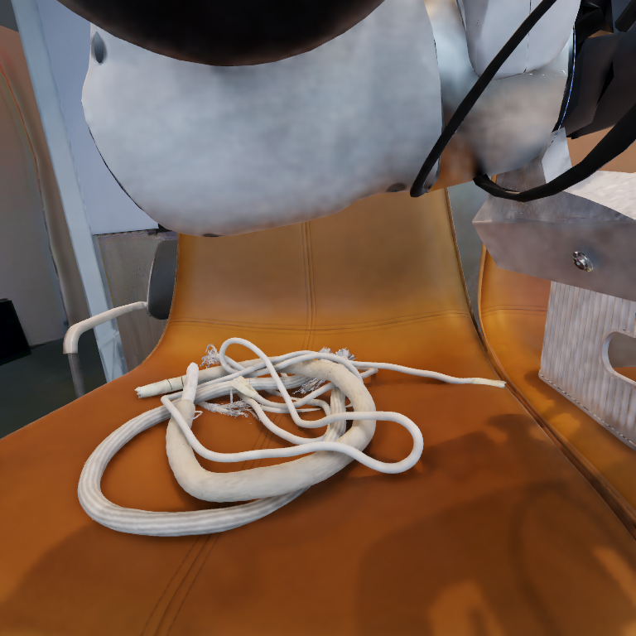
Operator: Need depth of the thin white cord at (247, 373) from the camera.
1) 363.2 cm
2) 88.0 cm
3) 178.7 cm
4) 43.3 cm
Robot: 4
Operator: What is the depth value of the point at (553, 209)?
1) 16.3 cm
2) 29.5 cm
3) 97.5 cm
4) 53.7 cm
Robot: 1
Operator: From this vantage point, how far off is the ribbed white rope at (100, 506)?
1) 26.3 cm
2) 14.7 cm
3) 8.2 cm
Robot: 1
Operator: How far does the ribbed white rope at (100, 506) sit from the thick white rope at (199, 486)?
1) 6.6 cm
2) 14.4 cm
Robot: 1
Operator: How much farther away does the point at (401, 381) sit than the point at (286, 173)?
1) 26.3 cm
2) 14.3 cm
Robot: 1
